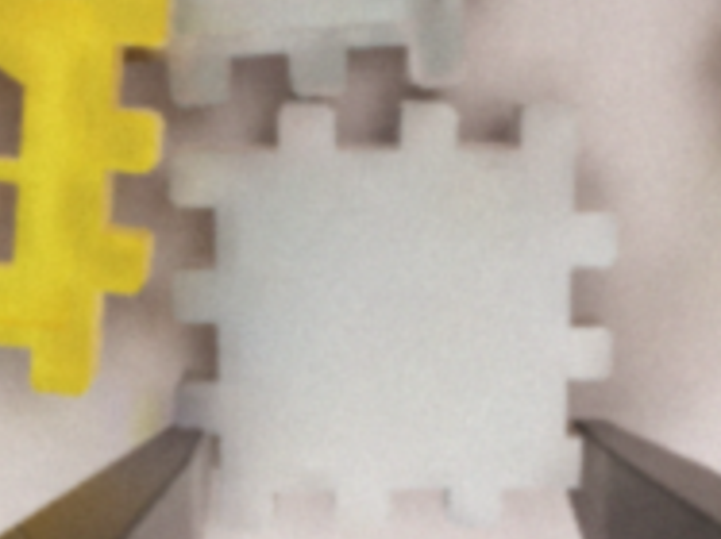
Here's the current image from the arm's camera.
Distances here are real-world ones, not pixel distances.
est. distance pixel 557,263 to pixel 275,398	3.8 cm
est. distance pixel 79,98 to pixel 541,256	5.8 cm
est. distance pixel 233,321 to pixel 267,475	2.0 cm
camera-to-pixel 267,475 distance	10.4 cm
